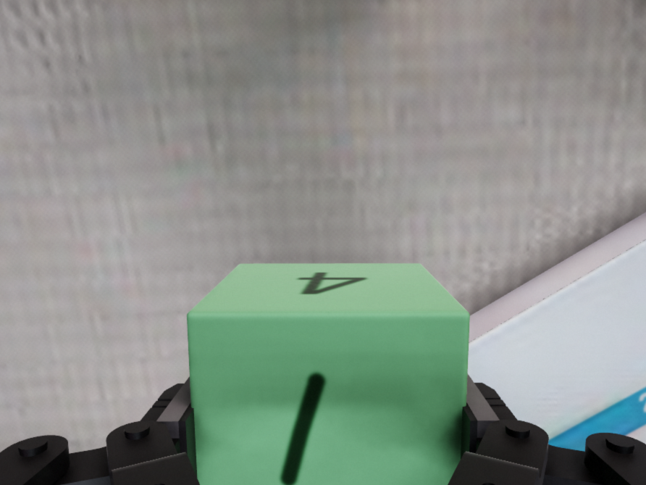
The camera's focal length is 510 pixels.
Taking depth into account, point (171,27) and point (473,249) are 16.2 centimetres apart.
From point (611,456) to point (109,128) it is 21.6 centimetres.
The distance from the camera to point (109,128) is 22.5 centimetres.
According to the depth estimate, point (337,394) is 11.9 centimetres from the camera.
